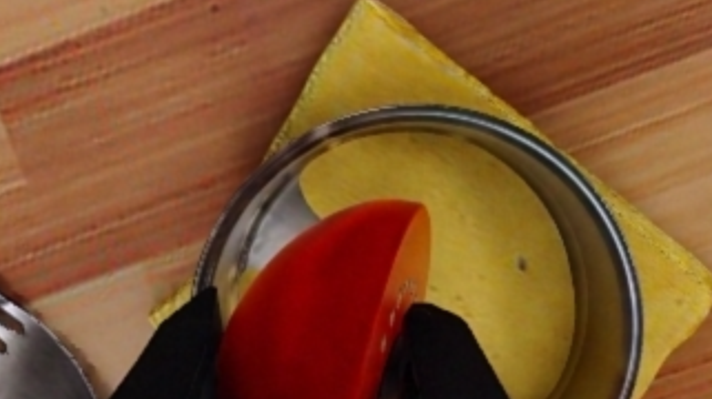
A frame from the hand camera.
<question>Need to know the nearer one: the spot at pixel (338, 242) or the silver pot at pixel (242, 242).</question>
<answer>The spot at pixel (338, 242)</answer>
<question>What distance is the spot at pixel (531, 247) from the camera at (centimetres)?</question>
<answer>18.7 centimetres</answer>
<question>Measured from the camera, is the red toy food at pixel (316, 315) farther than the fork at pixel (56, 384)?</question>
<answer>No</answer>
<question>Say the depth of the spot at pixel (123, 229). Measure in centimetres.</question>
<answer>19.3 centimetres</answer>
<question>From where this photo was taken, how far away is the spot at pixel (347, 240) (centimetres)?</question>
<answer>11.0 centimetres</answer>
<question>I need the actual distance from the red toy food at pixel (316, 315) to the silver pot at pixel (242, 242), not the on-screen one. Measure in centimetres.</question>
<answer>8.4 centimetres</answer>
